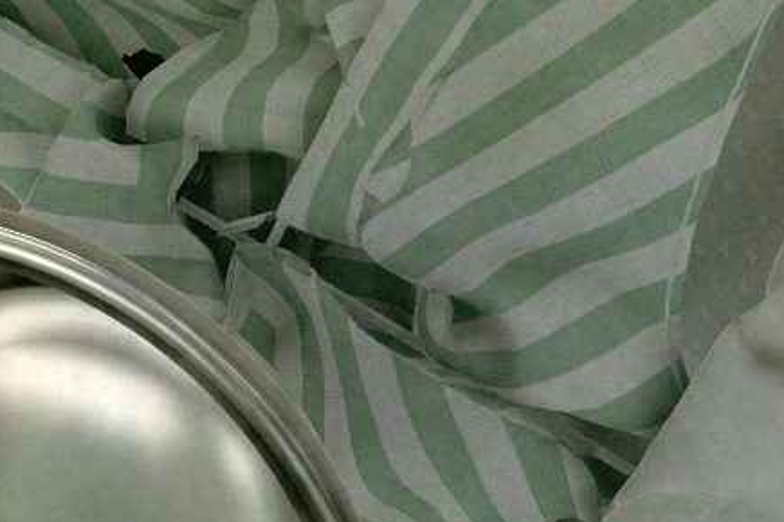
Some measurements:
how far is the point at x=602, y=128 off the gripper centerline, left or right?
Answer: right: 5.1 cm
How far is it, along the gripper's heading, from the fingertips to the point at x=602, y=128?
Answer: around 9.8 cm
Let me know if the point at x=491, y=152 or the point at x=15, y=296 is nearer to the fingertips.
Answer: the point at x=15, y=296
